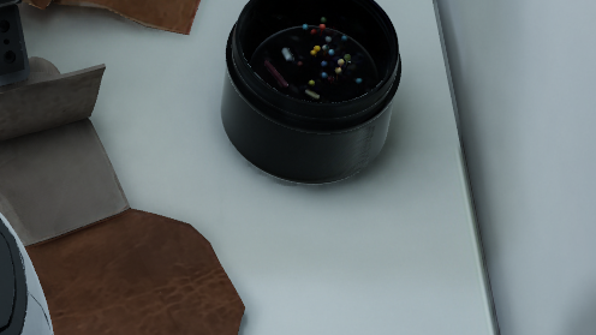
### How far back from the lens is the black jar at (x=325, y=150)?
About 133 cm

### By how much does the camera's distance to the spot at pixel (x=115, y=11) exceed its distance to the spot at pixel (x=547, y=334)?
About 19 cm

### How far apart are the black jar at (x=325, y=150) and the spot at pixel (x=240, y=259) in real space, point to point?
About 7 cm

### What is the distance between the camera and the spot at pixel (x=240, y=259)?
About 133 cm

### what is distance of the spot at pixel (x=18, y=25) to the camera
About 129 cm

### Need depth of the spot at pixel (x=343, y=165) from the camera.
About 135 cm

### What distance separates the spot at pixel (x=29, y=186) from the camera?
About 134 cm

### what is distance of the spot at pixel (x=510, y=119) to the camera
About 128 cm

